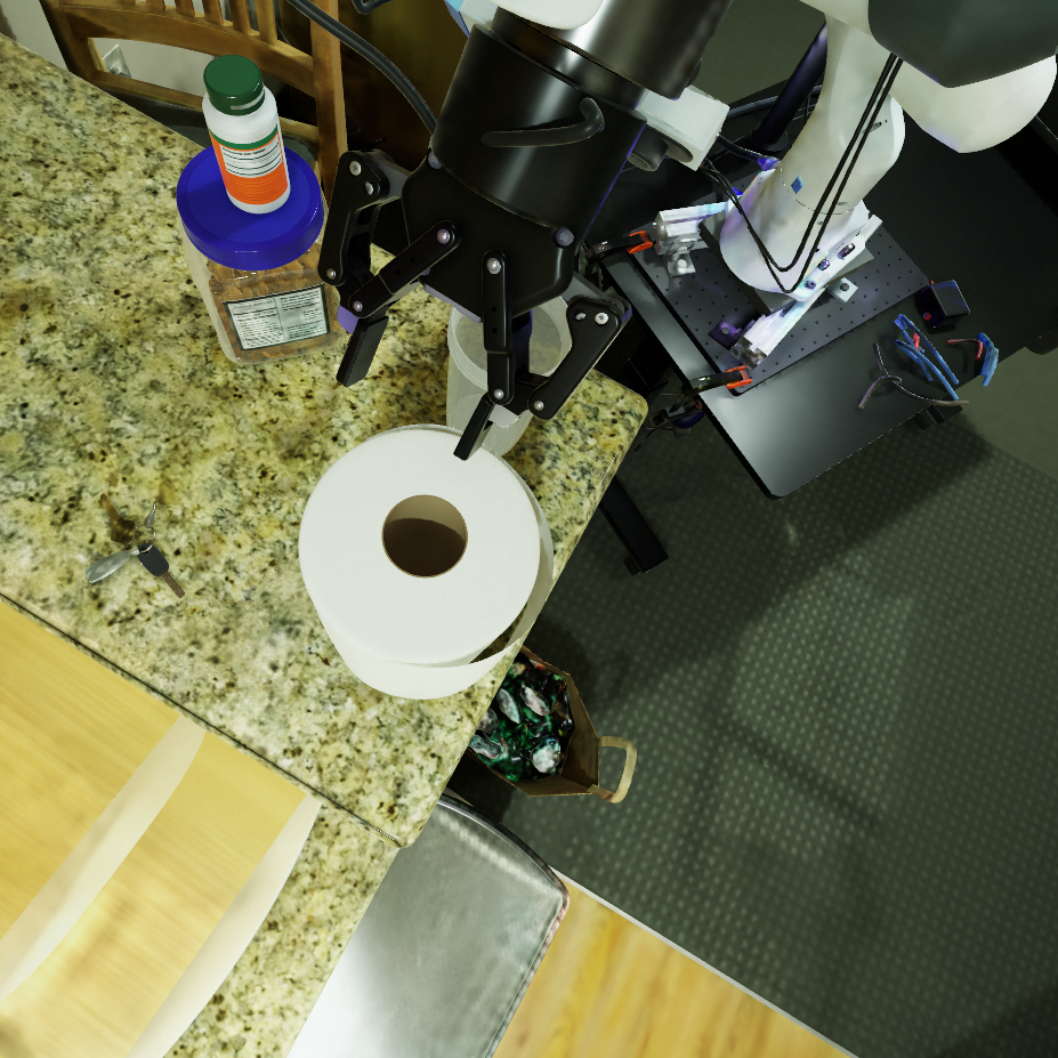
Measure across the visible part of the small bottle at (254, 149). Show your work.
Physical size ≈ 4.9 cm
Edge pixels: (216, 156), (283, 145)
Size in the image = √((283 − 216)² + (156 − 145)²) = 68 px
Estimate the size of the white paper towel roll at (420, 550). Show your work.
Physical size ≈ 14.4 cm
Edge pixels: (352, 448), (496, 663)
Size in the image = √((496 − 352)² + (663 − 448)²) = 259 px
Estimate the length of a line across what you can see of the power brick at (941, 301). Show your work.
Physical size ≈ 7.0 cm
Edge pixels: (933, 283), (952, 323)
Size in the image = √((952 − 933)² + (323 − 283)²) = 44 px
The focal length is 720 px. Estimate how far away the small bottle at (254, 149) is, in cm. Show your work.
Distance = focal length × physical size / size in the image = 720 × 4.9 / 68 = 51.9 cm
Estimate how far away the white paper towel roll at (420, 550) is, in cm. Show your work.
Distance = focal length × physical size / size in the image = 720 × 14.4 / 259 = 40.0 cm
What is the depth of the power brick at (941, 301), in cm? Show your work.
Distance = focal length × physical size / size in the image = 720 × 7.0 / 44 = 114.5 cm
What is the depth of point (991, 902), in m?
1.589
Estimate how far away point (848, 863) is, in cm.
157.9
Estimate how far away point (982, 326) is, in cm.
113.3
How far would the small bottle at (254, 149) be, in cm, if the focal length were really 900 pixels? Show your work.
Distance = focal length × physical size / size in the image = 900 × 4.9 / 68 = 64.9 cm
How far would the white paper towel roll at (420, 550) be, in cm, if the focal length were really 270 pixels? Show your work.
Distance = focal length × physical size / size in the image = 270 × 14.4 / 259 = 15.0 cm
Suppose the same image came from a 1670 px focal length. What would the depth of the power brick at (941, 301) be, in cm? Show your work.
Distance = focal length × physical size / size in the image = 1670 × 7.0 / 44 = 265.7 cm
